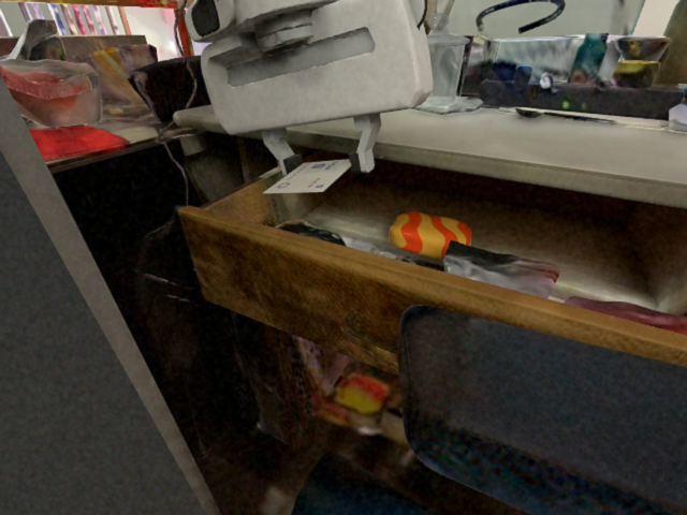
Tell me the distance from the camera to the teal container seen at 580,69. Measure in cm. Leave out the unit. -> 47.2
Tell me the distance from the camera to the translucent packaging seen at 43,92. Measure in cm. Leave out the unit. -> 44.8
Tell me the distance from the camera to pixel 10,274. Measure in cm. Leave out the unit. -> 6.4
